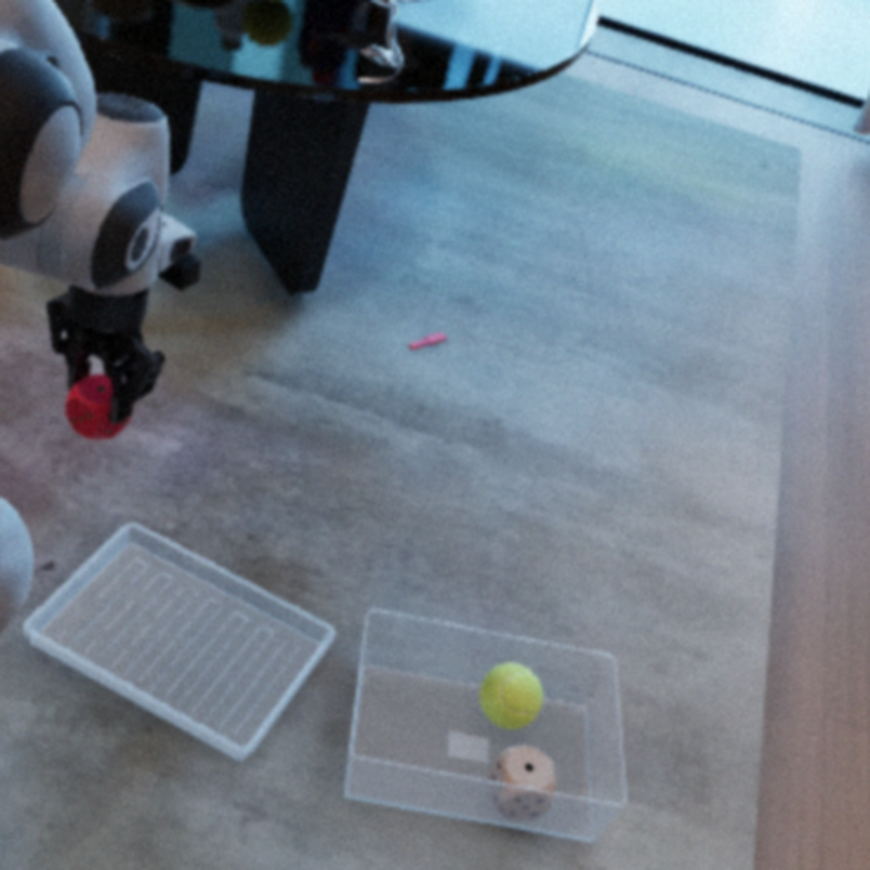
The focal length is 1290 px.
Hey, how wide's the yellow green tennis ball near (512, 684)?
6 cm
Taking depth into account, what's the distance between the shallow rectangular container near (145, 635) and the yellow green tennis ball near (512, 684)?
37 cm
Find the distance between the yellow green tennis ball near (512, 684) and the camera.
125 cm
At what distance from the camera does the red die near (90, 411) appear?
129 cm
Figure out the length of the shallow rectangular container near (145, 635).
26 cm
